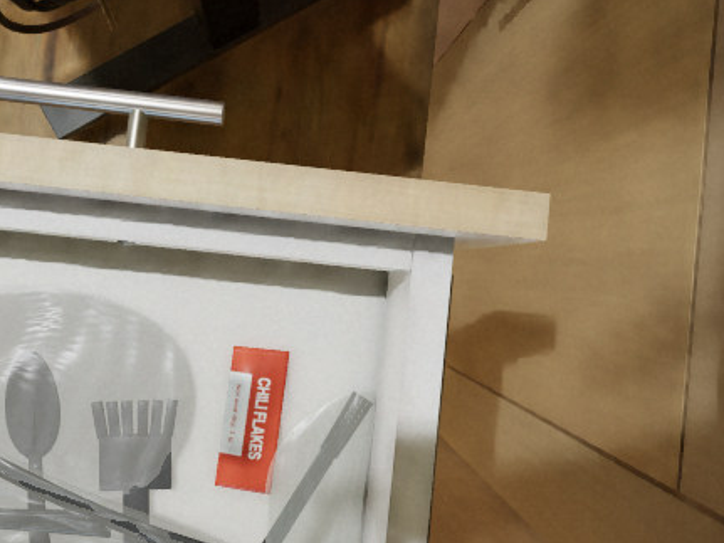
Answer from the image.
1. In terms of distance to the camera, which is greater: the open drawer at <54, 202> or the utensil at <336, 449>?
The utensil
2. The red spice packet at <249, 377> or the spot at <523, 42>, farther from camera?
The spot at <523, 42>
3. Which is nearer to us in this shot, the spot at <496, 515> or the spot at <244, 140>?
The spot at <496, 515>
